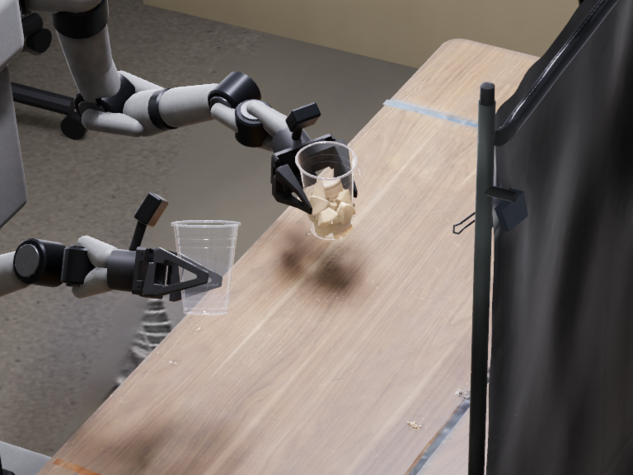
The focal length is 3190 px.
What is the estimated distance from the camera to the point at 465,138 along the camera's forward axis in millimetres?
5018

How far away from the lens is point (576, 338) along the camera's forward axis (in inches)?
154.79

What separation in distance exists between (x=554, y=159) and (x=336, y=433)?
880 millimetres

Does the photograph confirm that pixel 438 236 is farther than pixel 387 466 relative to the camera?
Yes

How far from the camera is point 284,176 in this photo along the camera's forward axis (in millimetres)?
4669

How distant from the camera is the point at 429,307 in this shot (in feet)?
15.317

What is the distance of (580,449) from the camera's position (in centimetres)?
405.6

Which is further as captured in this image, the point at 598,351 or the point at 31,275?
the point at 31,275

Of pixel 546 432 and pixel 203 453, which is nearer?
pixel 546 432

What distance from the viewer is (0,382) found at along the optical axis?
6019 millimetres

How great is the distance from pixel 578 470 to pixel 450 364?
0.523 meters

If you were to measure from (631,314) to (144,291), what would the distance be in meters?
0.669

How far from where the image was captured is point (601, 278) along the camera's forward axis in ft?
13.035

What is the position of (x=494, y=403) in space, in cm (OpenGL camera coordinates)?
(20.4, -19.1, -366.3)

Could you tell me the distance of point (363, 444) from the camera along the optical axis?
4.423 metres

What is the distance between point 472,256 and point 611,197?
84.3 cm

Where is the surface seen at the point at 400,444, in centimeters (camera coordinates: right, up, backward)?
(11.7, -28.6, -441.8)
